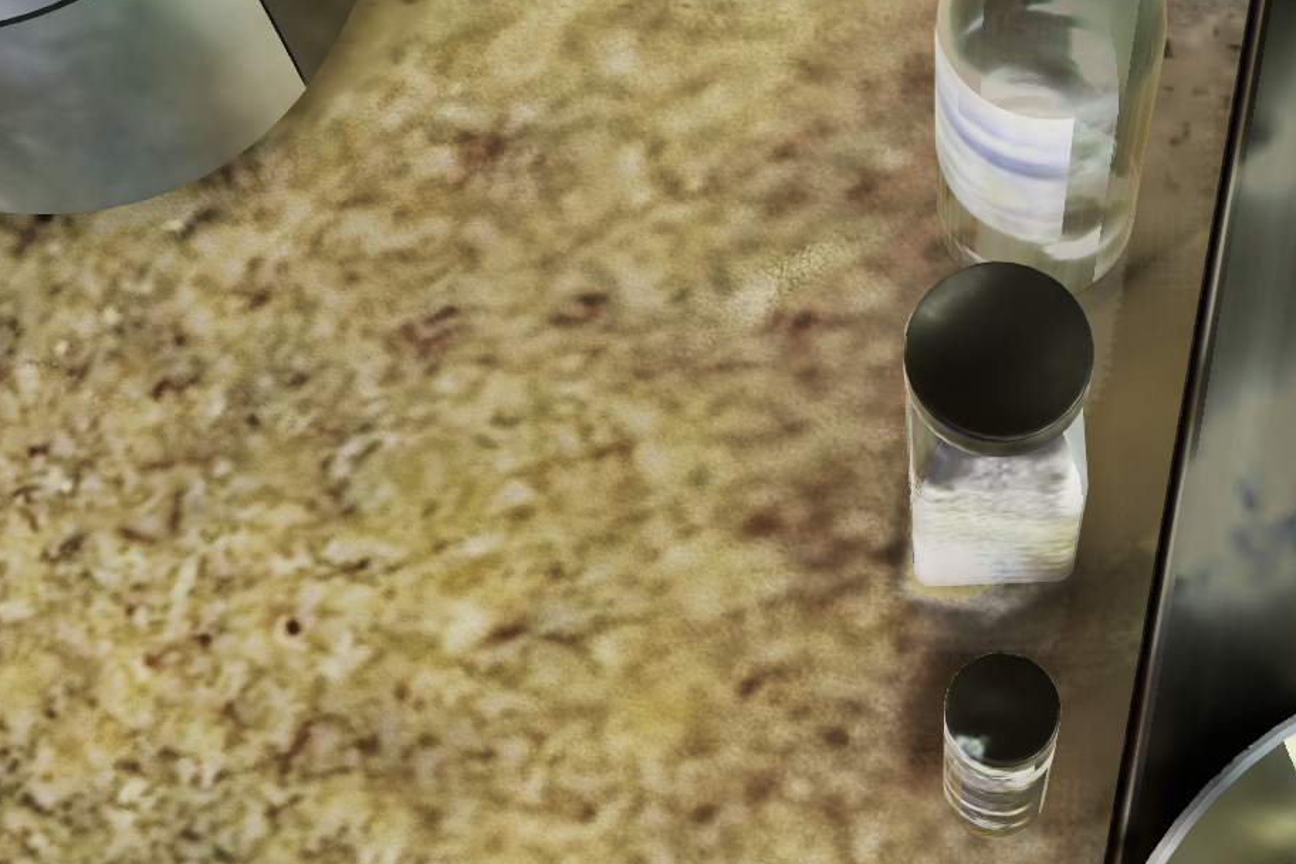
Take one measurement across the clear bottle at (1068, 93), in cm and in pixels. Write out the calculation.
Actual span ≈ 6.6 cm
Edge pixels: (935, 84), (1155, 99)
Apparent span = √((1155 − 935)² + (99 − 84)²) = 221 px
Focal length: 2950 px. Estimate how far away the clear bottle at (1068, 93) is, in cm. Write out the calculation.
Distance = focal length × actual span / apparent span = 2950 × 6.6 / 221 = 88.1 cm
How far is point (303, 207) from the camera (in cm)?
104.4
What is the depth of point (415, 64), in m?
1.06
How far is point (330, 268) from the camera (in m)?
1.04
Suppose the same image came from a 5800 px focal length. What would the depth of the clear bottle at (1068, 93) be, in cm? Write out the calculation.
Distance = focal length × actual span / apparent span = 5800 × 6.6 / 221 = 173.2 cm
